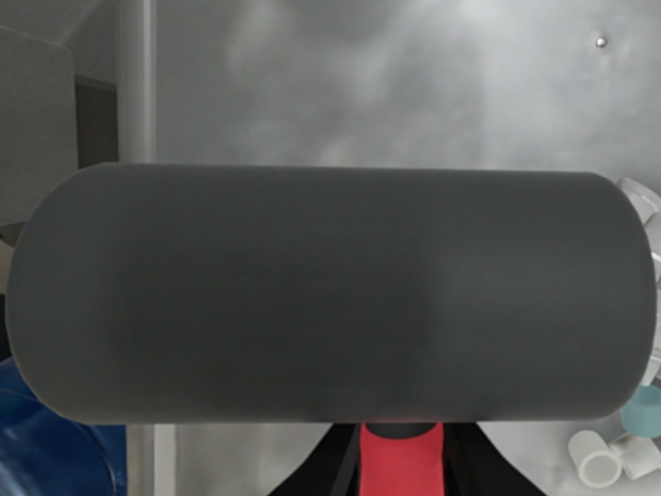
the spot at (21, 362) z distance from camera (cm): 7.3
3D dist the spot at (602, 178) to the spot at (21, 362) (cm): 10.1
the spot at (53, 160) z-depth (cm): 46.1
